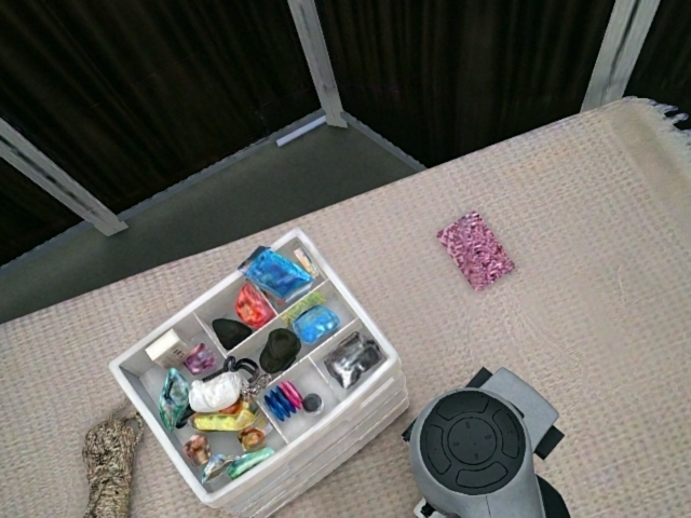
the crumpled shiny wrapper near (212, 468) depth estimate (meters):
0.699
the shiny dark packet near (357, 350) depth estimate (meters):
0.743
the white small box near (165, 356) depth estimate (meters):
0.720
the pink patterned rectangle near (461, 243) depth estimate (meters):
0.976
